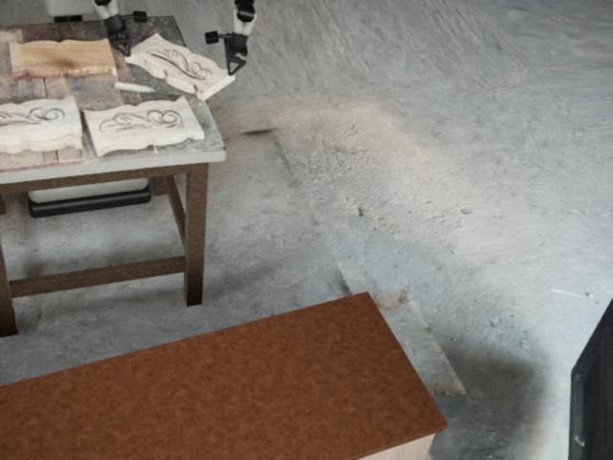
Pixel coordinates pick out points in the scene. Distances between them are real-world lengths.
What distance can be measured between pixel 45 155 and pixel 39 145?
35 mm

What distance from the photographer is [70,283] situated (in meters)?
2.897

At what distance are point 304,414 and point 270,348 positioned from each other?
0.713ft

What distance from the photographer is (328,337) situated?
2255 millimetres

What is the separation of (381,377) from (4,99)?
1.479 meters

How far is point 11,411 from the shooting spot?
1982 millimetres

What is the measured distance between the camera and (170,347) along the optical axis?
7.121 feet

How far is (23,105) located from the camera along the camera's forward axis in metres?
2.530

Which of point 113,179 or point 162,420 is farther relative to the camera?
point 113,179

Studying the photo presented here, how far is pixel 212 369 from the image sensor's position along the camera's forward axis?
2.136m

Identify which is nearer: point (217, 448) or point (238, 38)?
point (217, 448)

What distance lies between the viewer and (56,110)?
99.53 inches

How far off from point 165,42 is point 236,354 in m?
1.266

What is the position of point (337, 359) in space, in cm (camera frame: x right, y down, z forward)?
(8.3, 34.4, 220.5)

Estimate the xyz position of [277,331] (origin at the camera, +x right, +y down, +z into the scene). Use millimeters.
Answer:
(-79, 273, 2251)

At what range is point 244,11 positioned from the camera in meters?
2.697

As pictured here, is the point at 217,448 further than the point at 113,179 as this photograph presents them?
No
